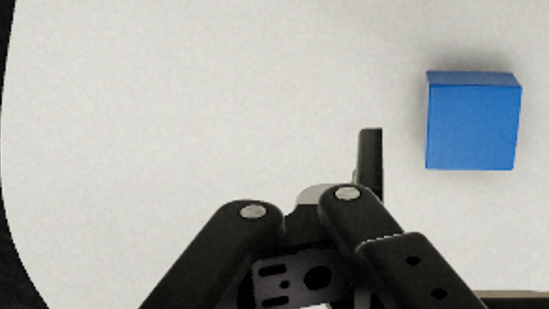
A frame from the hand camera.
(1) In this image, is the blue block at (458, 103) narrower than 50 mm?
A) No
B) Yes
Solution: B)
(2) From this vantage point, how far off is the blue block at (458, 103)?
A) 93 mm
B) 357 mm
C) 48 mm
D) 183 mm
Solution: D)
